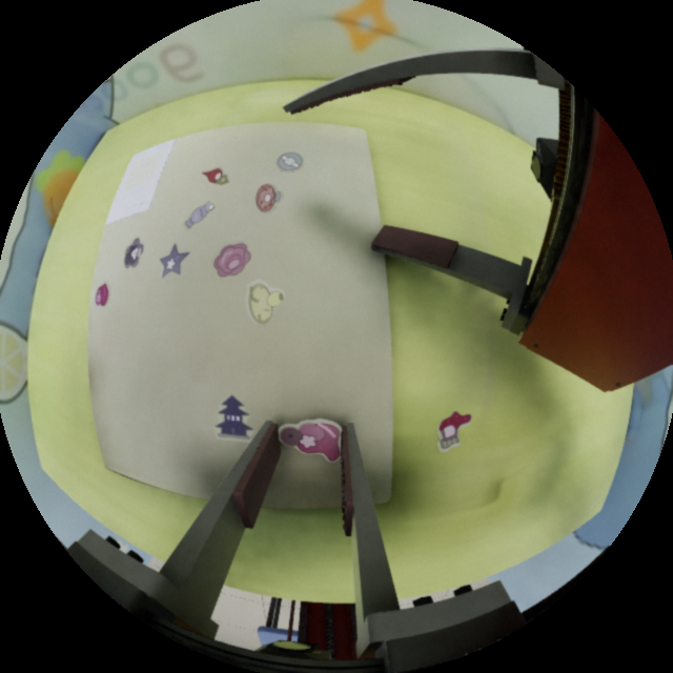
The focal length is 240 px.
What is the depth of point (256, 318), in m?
0.138
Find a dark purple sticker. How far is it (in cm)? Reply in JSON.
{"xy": [236, 413], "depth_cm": 13.4}
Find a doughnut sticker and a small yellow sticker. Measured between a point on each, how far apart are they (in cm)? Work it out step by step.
Doughnut sticker: at (272, 197), depth ≈ 14.5 cm
Small yellow sticker: at (256, 293), depth ≈ 13.9 cm
Gap in the image plane ≈ 7.3 cm
Depth gap = 14.5 - 13.9 = 0.6 cm
Total distance = √(gap in the image plane² + depth gap²) = √(7.3² + 0.6²) = 7.3 cm
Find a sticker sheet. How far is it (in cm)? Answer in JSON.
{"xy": [179, 321], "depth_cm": 13.2}
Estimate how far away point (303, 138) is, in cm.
15.3
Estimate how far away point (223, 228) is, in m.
0.139
